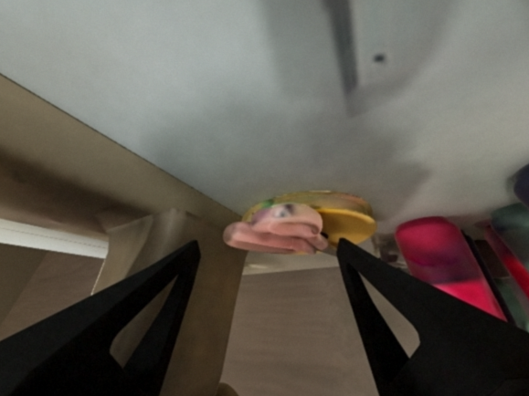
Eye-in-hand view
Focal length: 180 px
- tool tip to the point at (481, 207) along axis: 0.035 m.
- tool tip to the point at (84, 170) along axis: 0.009 m.
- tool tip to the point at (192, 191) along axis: 0.020 m.
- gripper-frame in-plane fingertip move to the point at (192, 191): 0.051 m left, then 0.030 m up.
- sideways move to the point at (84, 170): 0.102 m left.
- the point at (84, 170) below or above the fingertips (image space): Above.
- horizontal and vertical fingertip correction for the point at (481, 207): 0.176 m right, then 0.005 m up.
